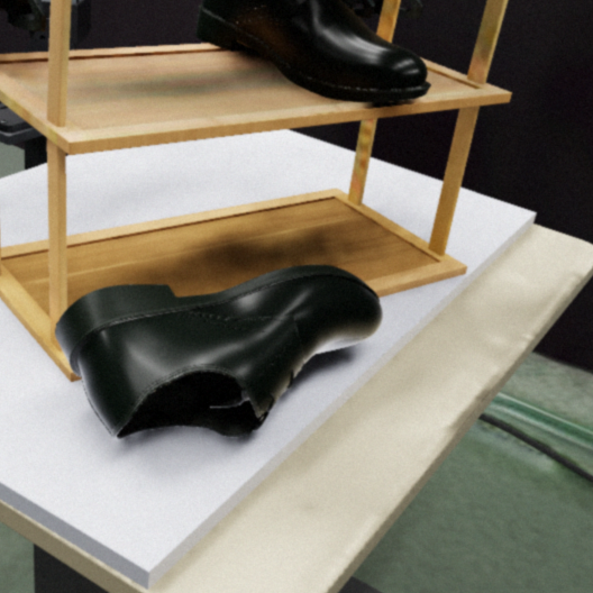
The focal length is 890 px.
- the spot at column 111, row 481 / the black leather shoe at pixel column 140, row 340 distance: 10.1 cm
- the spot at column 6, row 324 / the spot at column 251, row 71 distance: 32.6 cm
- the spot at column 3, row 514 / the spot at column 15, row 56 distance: 40.4 cm
